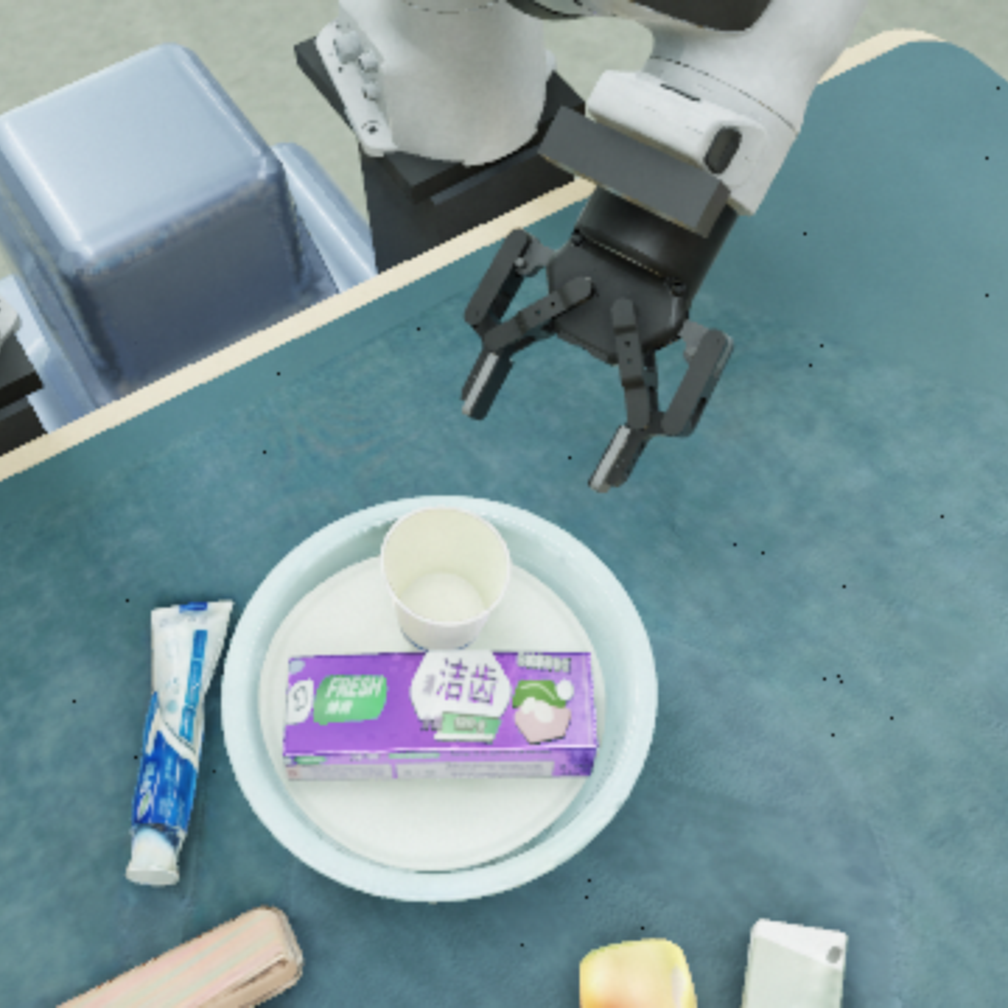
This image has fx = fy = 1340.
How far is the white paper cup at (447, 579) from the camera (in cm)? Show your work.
Actual span ≈ 7.6 cm
Edge pixels: (383, 579), (509, 579)
Span in the image = 509 - 383 = 126 px
Depth = focal length · actual span / span in the image = 1340 · 7.6 / 126 = 80.8 cm
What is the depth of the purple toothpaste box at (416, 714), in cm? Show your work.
Actual span ≈ 17.5 cm
Edge pixels: (285, 716), (595, 713)
Span in the image = √((595 - 285)² + (716 - 713)²) = 310 px
Depth = focal length · actual span / span in the image = 1340 · 17.5 / 310 = 75.6 cm
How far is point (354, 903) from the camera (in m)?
0.811
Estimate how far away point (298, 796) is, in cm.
76.7
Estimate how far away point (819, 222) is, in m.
1.067
